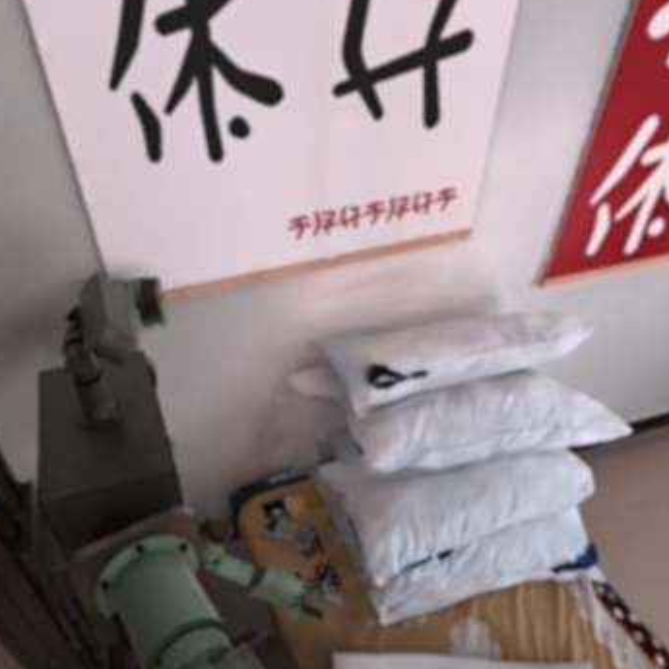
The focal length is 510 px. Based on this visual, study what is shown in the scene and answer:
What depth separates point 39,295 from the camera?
1029mm

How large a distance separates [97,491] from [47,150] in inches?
26.67

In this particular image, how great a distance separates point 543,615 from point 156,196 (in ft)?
4.660

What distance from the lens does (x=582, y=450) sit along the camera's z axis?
2339 millimetres

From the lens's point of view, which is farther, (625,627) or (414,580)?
(625,627)

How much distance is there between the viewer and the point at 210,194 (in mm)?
1078

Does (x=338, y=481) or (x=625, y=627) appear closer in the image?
(x=338, y=481)

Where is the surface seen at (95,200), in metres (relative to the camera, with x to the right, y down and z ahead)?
(-0.482, -0.251, 0.978)

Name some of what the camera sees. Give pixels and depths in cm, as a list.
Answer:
- white pillow (423,361): 127.7 cm
- hanging scroll (282,76): 103.4 cm

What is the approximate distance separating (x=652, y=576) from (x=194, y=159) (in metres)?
1.959

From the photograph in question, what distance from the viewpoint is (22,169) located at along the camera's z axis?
35.84 inches

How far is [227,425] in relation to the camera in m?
1.455

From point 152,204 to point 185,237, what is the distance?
9.7 centimetres

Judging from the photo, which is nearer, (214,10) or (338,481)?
(214,10)

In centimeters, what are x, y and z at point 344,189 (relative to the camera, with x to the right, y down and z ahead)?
(-0.7, -30.3, 121.2)

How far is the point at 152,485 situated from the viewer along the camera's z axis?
594 millimetres

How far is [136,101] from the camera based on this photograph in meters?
0.935

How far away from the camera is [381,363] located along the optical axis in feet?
4.167
